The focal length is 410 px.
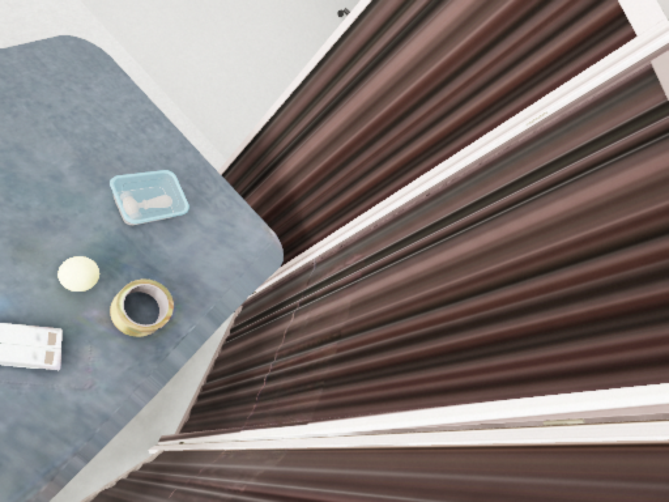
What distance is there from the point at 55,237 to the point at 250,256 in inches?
18.49

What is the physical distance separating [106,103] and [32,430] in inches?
30.88

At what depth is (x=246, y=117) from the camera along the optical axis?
242.3 centimetres

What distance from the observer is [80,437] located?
0.79 m

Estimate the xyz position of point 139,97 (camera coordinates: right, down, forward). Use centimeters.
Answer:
(-54.5, -42.9, 113.2)

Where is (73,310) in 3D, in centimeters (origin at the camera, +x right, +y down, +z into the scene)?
(-54.8, 12.5, 85.2)

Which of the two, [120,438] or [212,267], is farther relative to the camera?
[120,438]

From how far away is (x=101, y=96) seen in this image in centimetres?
106.2

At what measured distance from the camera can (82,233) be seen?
917 millimetres

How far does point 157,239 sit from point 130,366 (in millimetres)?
312

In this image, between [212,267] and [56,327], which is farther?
[212,267]

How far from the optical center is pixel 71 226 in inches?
35.67

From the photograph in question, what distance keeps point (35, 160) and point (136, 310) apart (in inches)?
15.85

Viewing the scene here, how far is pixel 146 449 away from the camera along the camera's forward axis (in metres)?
1.50

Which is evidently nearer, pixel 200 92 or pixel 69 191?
pixel 69 191

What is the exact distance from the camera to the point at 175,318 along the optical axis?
0.98 m

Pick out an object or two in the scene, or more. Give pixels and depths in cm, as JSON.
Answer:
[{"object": "long white flat bar", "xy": [46, 341], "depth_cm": 78.7}, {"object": "yellow ball", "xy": [77, 269], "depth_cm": 82.1}, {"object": "yellow tape roll", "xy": [132, 286], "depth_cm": 89.1}]

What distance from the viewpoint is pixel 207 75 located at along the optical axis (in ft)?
7.69
